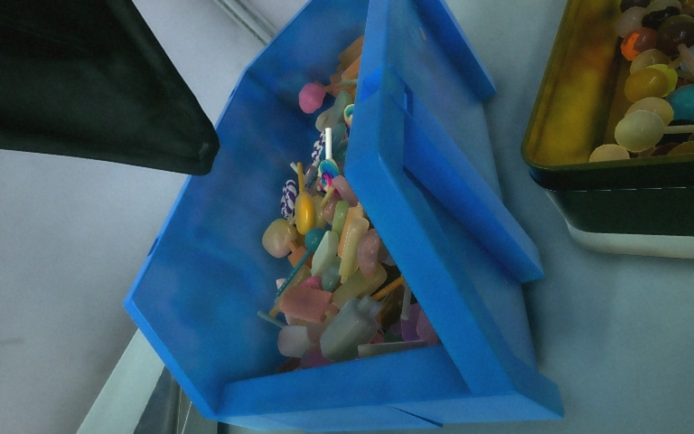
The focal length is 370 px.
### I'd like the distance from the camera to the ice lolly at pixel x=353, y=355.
14.7 centimeters

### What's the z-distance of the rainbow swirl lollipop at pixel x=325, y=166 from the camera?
20.2 centimeters

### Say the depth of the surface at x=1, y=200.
45.9 centimeters

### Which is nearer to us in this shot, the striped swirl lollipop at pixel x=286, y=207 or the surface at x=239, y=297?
the surface at x=239, y=297

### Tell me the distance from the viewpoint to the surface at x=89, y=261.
51.5 centimeters

